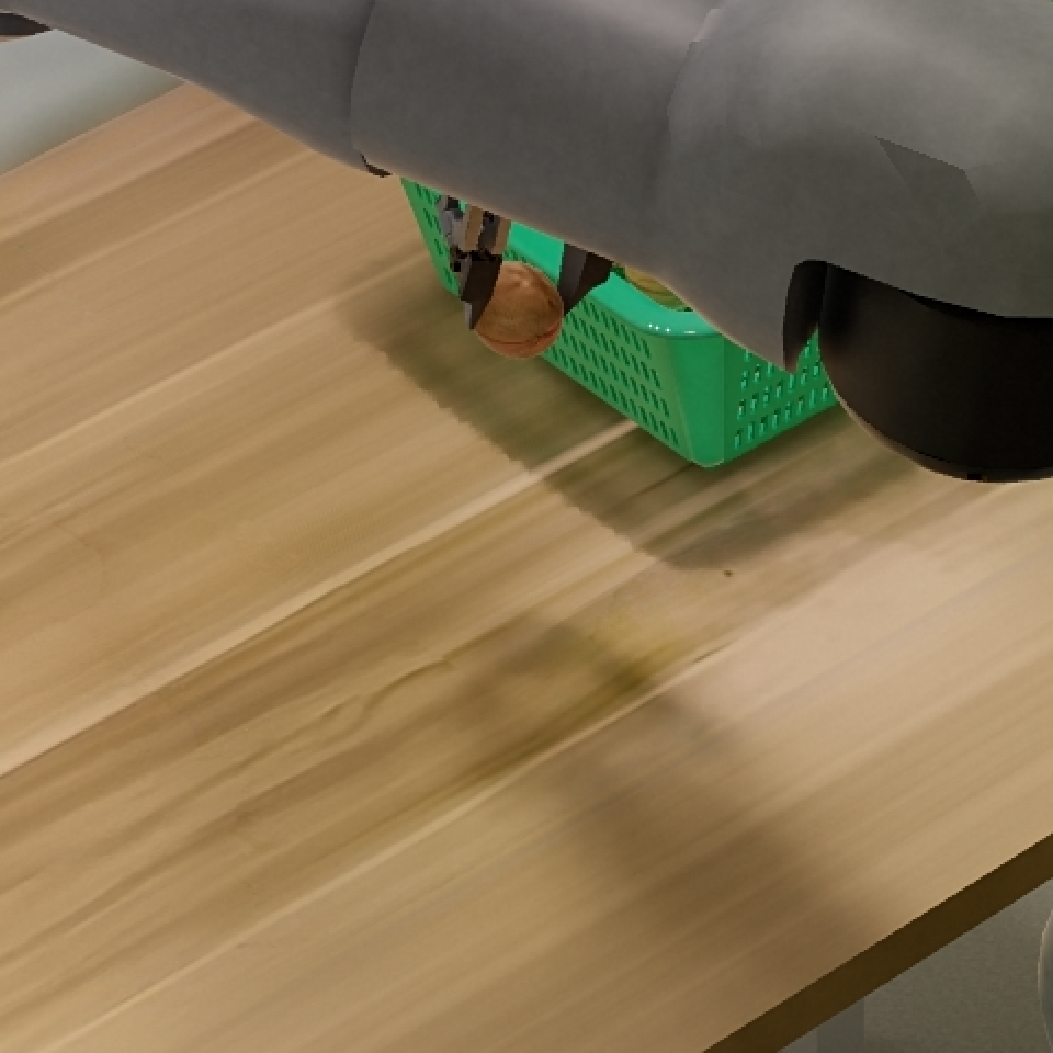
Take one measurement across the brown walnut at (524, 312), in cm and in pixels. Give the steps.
Physical size: about 3.6 cm
Endpoints: (505, 357), (542, 272)
Size in pixels = sqrt((542 - 505)^2 + (357 - 272)^2) = 93 px
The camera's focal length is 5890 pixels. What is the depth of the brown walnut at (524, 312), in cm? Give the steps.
Distance from the camera = focal length * physical size / size in pixels = 5890 * 3.6 / 93 = 228.0 cm
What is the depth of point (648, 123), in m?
1.664
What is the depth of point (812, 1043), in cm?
323.4
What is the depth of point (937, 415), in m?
1.666
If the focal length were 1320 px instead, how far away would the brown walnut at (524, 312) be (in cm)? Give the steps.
Distance from the camera = focal length * physical size / size in pixels = 1320 * 3.6 / 93 = 51.1 cm
